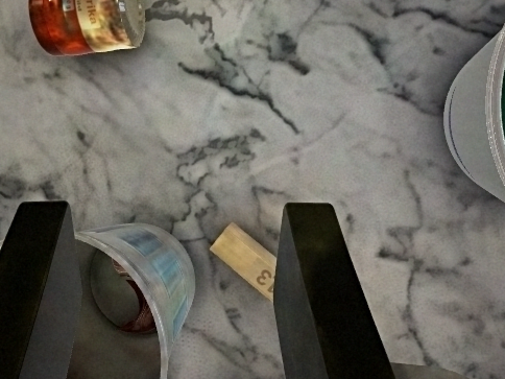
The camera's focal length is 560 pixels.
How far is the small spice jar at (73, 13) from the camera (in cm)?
31.7
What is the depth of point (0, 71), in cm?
35.3
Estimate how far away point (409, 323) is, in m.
0.302
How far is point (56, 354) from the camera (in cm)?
7.5
